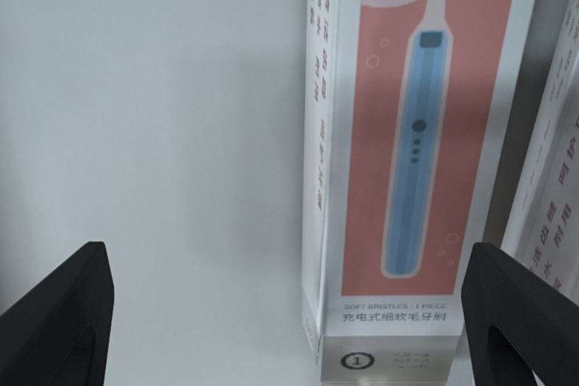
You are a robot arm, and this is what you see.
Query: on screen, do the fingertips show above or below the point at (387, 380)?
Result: above
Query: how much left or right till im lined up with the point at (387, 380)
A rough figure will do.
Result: right: 4 centimetres
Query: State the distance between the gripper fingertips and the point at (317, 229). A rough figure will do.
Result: 8 centimetres
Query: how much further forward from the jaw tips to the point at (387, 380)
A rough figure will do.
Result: 6 centimetres
